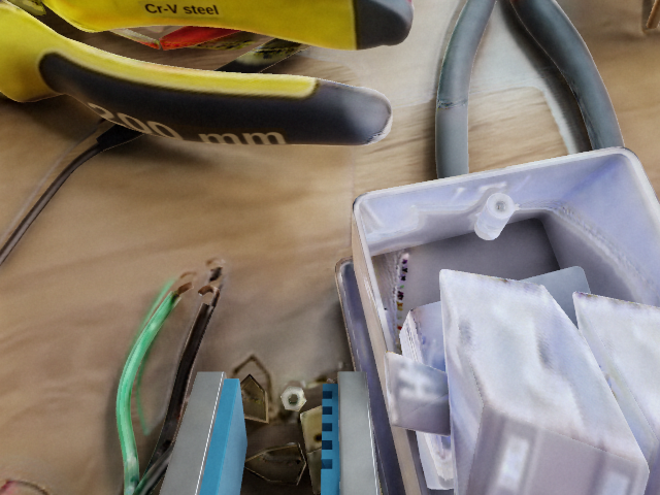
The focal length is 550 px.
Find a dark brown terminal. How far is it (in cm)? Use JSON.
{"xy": [278, 458], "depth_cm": 14.7}
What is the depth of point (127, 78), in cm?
15.8
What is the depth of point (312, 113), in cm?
15.2
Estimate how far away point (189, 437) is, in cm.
10.1
